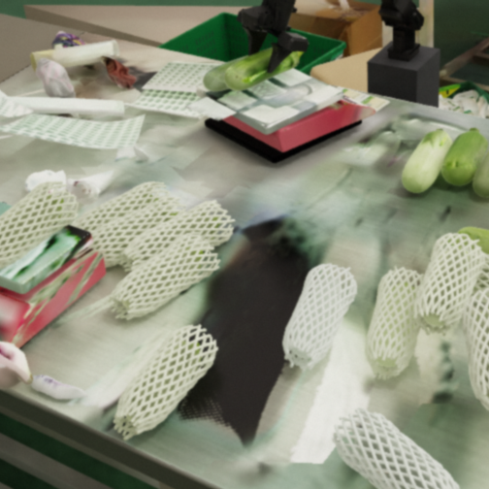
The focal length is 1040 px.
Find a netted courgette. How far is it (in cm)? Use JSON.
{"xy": [176, 364], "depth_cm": 167.8}
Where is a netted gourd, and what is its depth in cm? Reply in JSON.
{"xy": [450, 270], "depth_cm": 170.6}
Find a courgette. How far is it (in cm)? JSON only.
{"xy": [257, 73], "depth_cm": 227.0}
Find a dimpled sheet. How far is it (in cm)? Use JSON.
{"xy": [104, 137], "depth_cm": 239.9}
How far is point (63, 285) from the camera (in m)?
1.891
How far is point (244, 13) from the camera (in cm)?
221.0
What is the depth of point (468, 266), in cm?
171.4
